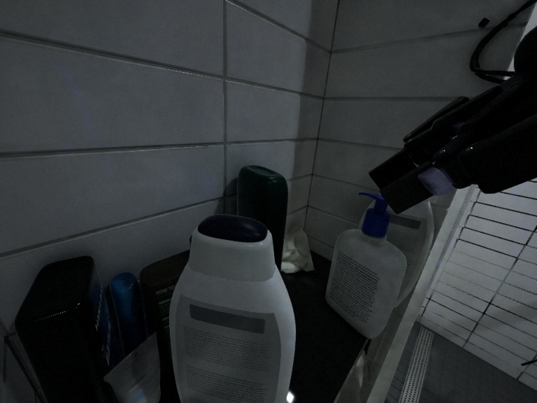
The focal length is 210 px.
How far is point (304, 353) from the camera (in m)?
0.287
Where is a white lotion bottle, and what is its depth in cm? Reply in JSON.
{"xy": [378, 279], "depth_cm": 27.7}
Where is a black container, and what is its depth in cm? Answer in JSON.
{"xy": [79, 336], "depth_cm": 14.7}
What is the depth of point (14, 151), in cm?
15.1
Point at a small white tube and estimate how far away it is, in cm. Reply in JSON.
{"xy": [145, 376], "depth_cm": 20.6}
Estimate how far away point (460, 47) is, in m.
0.272
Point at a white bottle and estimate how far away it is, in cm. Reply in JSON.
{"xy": [236, 318], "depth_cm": 14.5}
